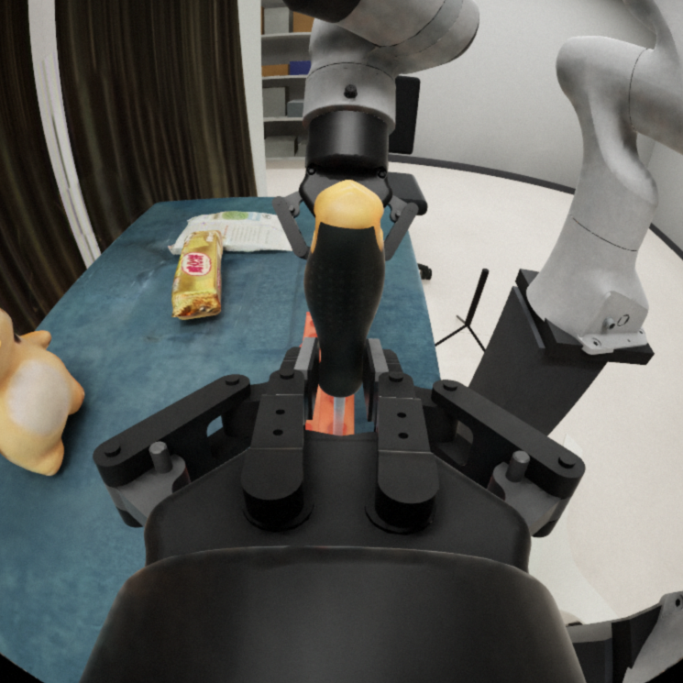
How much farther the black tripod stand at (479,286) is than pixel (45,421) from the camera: 931 millimeters.
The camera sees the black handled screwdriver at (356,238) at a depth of 101 millimeters.
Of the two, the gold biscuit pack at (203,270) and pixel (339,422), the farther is the gold biscuit pack at (203,270).
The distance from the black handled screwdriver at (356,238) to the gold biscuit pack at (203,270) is 370 millimeters.
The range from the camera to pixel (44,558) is 188 millimeters.
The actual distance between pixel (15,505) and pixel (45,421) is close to 124 millimeters.
